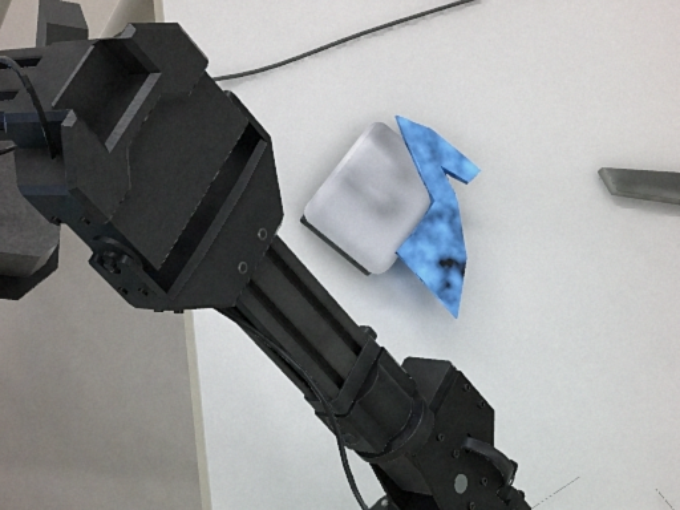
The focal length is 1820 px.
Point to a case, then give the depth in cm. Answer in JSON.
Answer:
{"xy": [407, 213], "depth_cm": 126.9}

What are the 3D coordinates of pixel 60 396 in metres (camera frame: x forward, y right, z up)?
(1.924, -0.296, -0.150)

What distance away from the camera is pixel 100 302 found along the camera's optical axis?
6.463 ft

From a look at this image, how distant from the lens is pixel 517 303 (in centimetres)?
131.7

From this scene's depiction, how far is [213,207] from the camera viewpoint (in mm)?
843

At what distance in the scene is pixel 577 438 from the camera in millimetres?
1300

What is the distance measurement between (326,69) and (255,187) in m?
0.48

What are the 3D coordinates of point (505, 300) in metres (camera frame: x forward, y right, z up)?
(1.314, 0.120, -0.033)

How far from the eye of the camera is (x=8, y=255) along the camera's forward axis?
1.11 m

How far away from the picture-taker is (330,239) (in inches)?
50.11

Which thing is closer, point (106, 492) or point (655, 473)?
point (655, 473)

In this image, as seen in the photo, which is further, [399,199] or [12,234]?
[399,199]

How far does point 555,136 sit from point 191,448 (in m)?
0.73

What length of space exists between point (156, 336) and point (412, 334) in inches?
29.26

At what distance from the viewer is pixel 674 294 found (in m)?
1.36

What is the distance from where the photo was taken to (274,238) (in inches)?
34.20

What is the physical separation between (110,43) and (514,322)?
0.58 metres

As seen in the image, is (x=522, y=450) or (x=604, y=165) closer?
(x=522, y=450)
